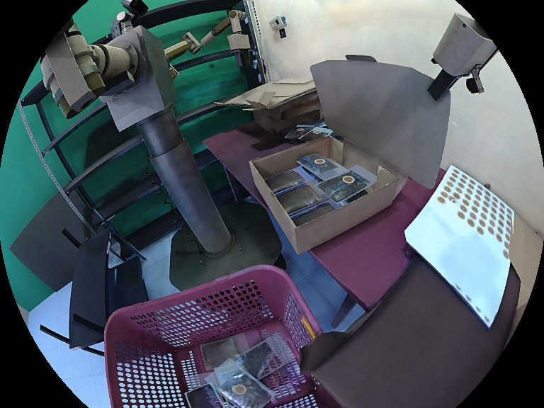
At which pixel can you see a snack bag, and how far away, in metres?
(298, 178), 0.580 metres

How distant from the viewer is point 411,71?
233mm

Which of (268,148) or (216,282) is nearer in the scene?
(216,282)

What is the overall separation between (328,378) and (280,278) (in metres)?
0.254

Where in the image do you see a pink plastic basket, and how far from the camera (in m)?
(277, 290), 0.460 m

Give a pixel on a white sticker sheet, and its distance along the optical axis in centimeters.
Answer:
(462,261), 24.9 centimeters

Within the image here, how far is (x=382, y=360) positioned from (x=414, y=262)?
0.204 metres

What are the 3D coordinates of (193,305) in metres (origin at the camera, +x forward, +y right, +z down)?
(0.411, -0.202, 0.262)

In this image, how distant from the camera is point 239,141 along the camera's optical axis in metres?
0.953

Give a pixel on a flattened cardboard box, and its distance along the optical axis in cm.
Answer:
[286,88], 84.0 cm

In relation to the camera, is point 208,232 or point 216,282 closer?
point 216,282

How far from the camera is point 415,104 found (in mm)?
278

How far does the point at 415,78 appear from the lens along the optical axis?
0.235 meters

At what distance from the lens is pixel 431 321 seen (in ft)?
0.668

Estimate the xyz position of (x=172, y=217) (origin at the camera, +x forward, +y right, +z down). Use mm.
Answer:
(1682, -980, 136)

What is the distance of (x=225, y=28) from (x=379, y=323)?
1.307m

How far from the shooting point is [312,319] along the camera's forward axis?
1.017ft

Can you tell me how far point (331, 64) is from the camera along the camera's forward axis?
0.431 meters

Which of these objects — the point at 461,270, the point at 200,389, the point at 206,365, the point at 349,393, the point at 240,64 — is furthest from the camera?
the point at 240,64

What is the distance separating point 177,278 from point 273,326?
569mm

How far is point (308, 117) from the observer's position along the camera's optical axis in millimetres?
948
